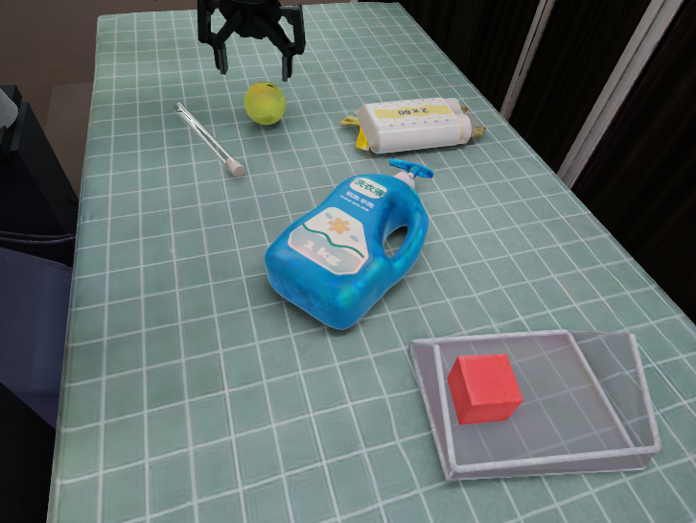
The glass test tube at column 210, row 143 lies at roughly 69.0 cm from the camera.
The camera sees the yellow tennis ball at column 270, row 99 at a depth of 71.3 cm.
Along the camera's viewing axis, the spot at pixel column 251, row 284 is 54.4 cm out.
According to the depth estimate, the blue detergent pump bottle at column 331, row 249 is 48.9 cm from the camera.
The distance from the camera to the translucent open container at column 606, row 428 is 45.3 cm.
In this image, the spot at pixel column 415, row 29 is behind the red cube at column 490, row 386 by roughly 63.1 cm.
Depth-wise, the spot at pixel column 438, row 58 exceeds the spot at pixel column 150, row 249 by 39.3 cm.
